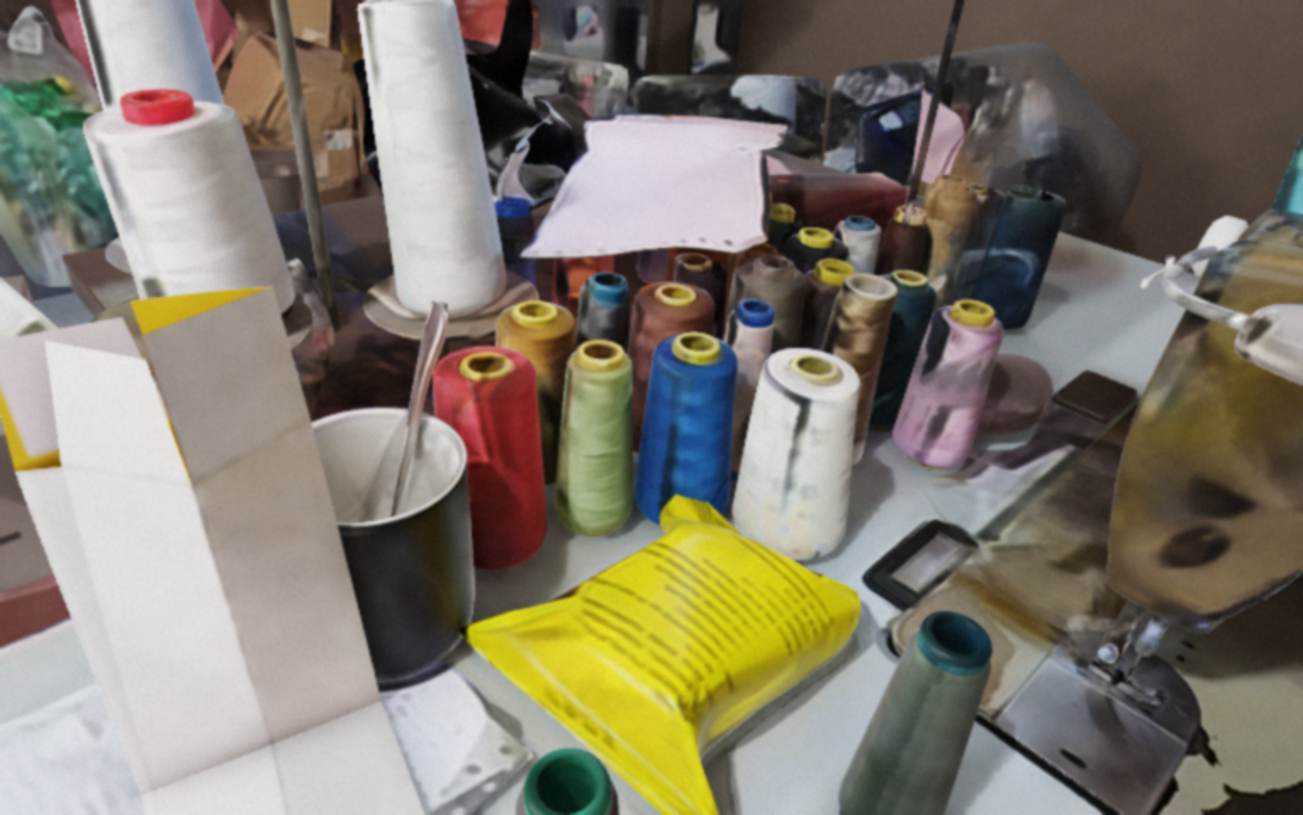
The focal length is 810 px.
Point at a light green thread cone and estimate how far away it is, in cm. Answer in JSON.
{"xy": [592, 498], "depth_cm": 42.9}
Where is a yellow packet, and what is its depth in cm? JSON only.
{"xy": [637, 676], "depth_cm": 31.6}
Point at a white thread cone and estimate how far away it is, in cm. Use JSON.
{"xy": [172, 140], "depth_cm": 36.3}
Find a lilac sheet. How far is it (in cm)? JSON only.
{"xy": [682, 157], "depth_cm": 56.6}
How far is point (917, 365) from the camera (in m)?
0.51
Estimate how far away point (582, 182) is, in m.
0.56
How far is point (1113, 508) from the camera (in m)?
0.34
